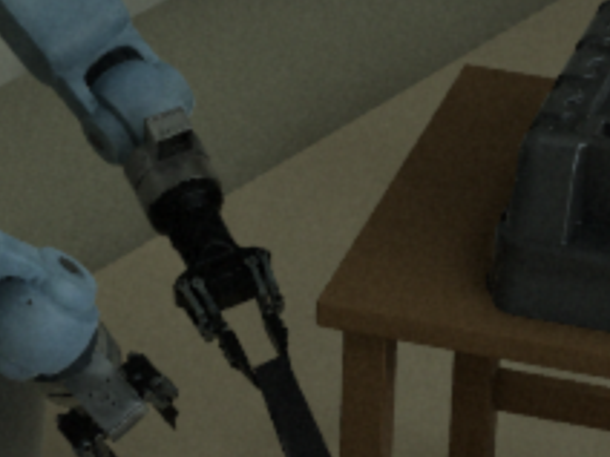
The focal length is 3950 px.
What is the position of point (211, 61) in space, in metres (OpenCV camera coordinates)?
(-0.106, -0.189, 4.477)

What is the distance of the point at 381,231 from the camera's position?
10.507ft

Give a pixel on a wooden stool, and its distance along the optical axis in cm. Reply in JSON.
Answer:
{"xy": [407, 268], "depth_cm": 315.0}

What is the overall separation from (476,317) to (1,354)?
37.1cm

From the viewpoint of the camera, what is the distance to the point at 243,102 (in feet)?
14.413

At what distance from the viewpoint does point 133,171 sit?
354.6 cm

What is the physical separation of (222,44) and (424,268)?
1398mm

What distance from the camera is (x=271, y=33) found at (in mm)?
4544

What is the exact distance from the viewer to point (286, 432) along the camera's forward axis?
135.54 inches

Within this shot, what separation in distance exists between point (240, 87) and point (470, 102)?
1.043m

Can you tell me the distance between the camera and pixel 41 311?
9.915 ft

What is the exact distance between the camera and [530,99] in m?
3.412

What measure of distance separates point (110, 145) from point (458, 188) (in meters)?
0.423

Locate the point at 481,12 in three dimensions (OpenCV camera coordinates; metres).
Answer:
(0.206, -0.251, 4.603)

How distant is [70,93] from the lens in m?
3.571
